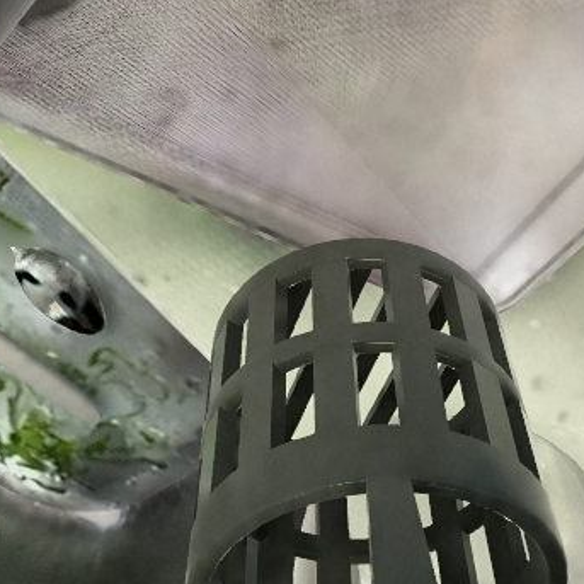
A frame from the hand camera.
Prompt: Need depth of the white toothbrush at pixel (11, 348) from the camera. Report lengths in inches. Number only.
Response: 17.3

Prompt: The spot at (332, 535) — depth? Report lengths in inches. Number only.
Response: 5.2

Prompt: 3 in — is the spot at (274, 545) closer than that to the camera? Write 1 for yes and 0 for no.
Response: 0

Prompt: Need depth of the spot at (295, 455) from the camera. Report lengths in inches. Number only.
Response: 3.6

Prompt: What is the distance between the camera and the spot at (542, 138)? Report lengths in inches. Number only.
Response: 6.0

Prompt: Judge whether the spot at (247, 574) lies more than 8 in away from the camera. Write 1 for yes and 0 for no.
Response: 1

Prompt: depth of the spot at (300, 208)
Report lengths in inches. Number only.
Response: 7.1

